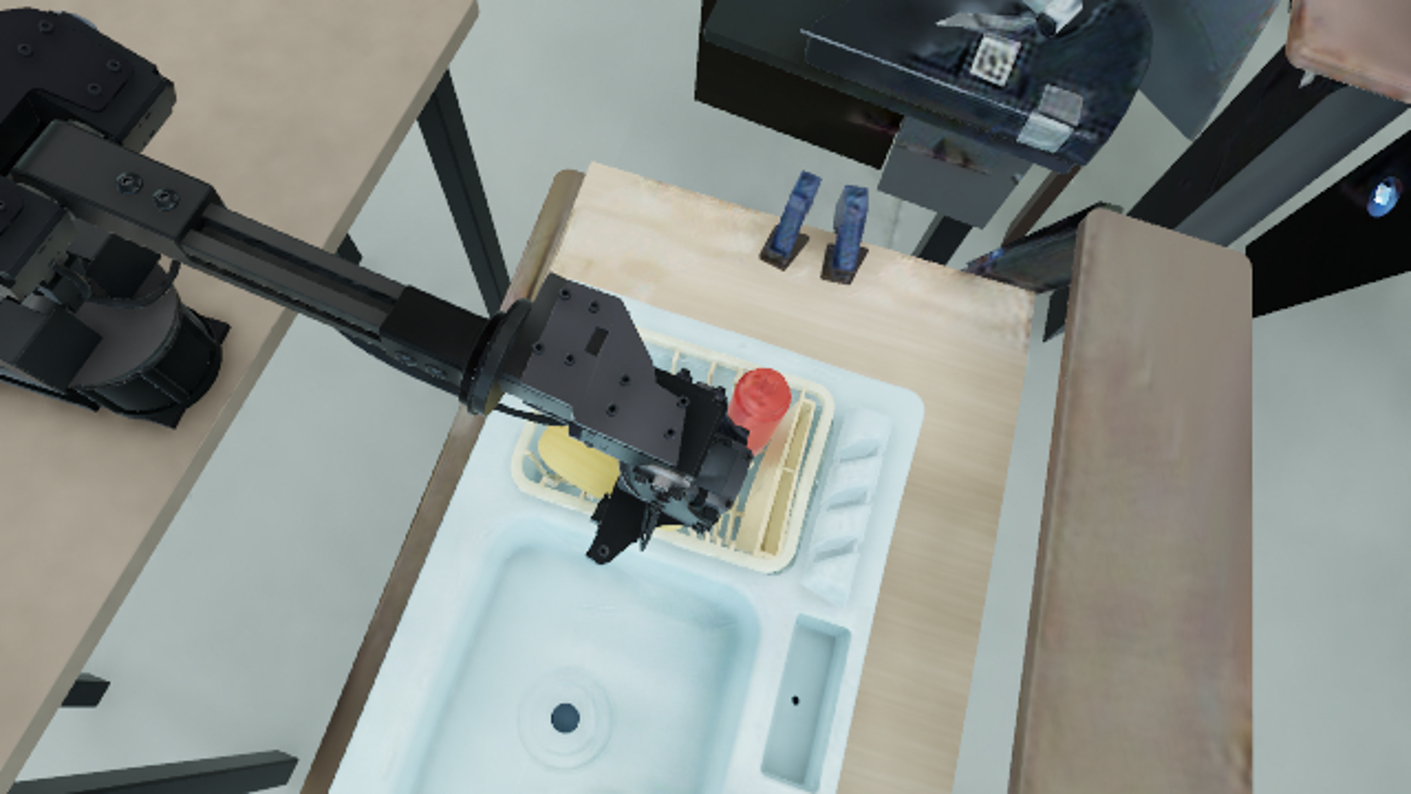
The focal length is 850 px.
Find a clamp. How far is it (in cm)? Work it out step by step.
Pixel: (854, 206)
Edges: (840, 284), (859, 187)
Apparent size = sqrt((859 - 840)**2 + (284 - 187)**2) = 99 px
Actual size ~ 7.6 cm
Depth = focal length * actual size / apparent size = 850 * 7.6 / 99 = 65.3 cm
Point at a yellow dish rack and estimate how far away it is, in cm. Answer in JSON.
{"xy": [766, 495], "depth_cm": 53.6}
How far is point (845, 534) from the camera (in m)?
0.513
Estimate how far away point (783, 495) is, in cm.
54.8
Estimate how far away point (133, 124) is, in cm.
32.4
